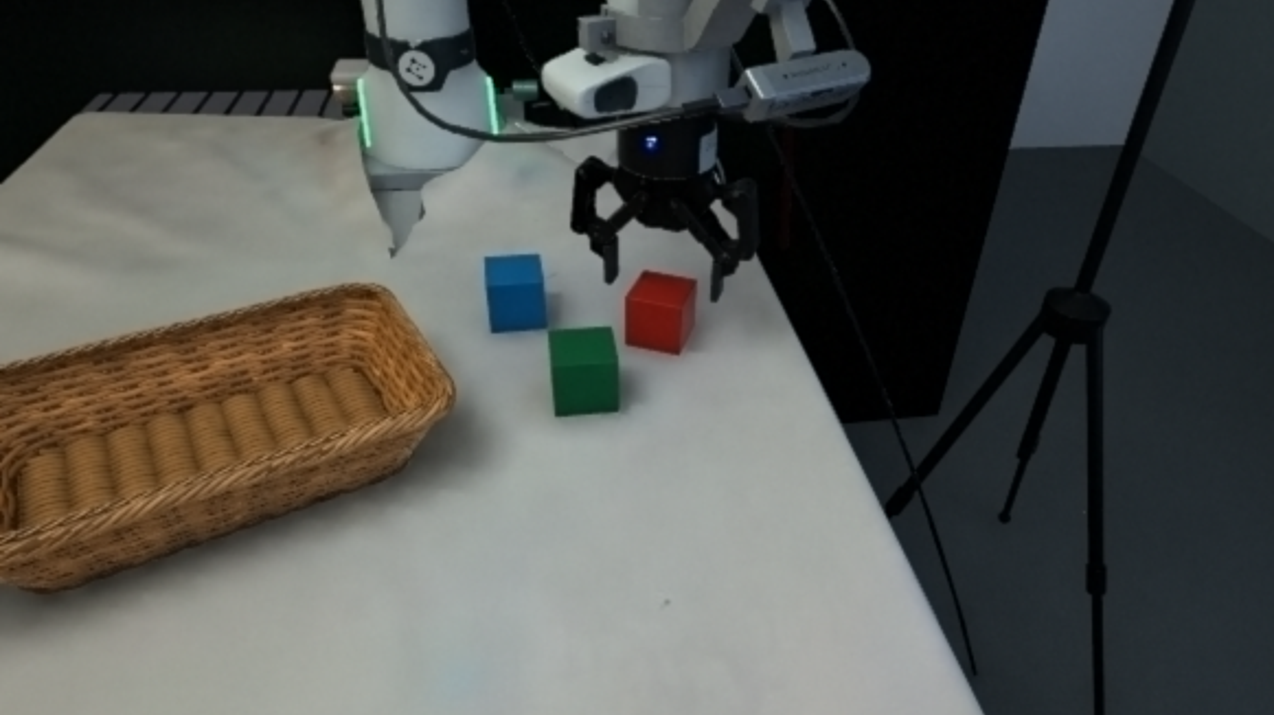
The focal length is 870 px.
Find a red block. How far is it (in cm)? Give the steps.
Location: (663, 316)
Edge pixels: (652, 350), (666, 274)
Span in the image = sqrt((666 - 652)^2 + (350 - 274)^2) = 77 px
Actual span ≈ 6.7 cm
Distance = focal length * actual span / span in the image = 870 * 6.7 / 77 = 75.7 cm
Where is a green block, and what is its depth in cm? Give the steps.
Location: (593, 378)
Edge pixels: (581, 329), (587, 414)
Span in the image = sqrt((587 - 581)^2 + (414 - 329)^2) = 85 px
Actual span ≈ 6.6 cm
Distance = focal length * actual span / span in the image = 870 * 6.6 / 85 = 67.6 cm
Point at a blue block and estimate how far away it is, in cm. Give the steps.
Location: (520, 312)
Edge pixels: (512, 254), (518, 331)
Span in the image = sqrt((518 - 512)^2 + (331 - 254)^2) = 77 px
Actual span ≈ 6.8 cm
Distance = focal length * actual span / span in the image = 870 * 6.8 / 77 = 76.8 cm
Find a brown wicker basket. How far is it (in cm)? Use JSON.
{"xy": [123, 492], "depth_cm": 57.2}
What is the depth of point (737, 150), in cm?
144.5
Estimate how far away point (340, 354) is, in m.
0.694
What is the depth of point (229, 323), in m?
0.649
